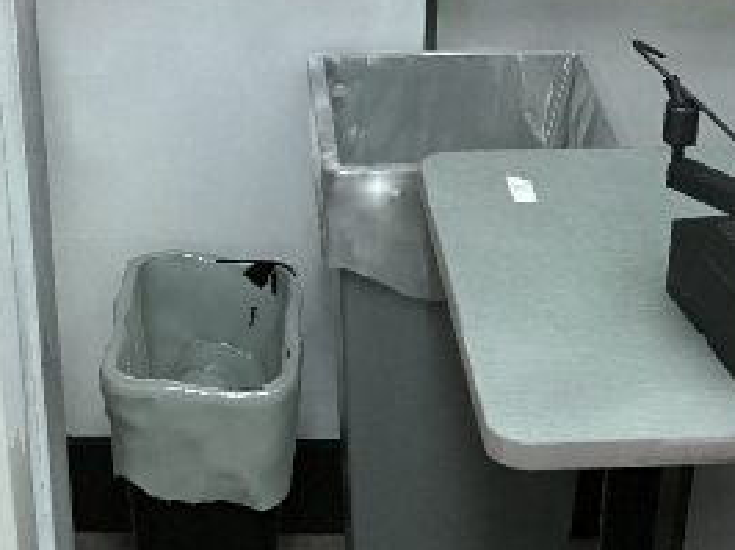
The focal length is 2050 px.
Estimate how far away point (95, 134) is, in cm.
264.8
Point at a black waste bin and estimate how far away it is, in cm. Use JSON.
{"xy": [227, 391], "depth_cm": 239.6}
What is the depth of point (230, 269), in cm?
268.6
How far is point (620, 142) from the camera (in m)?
2.342
